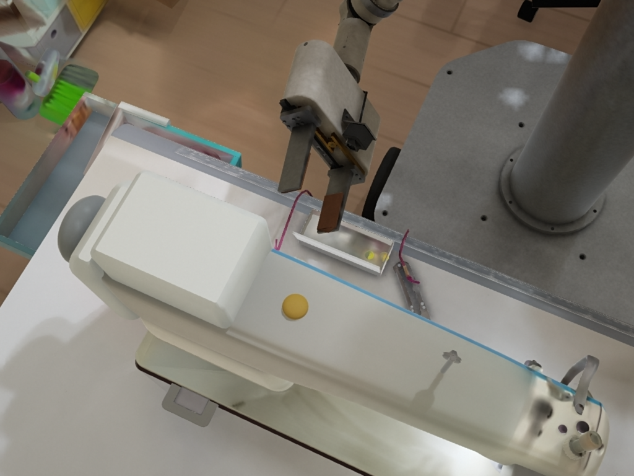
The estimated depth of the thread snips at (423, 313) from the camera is 32.4 in.
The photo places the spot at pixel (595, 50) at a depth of 34.1 in.
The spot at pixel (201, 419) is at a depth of 31.0 in.
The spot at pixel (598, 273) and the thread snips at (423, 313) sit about 21.4 in from each other.
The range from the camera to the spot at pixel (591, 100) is 36.2 in.
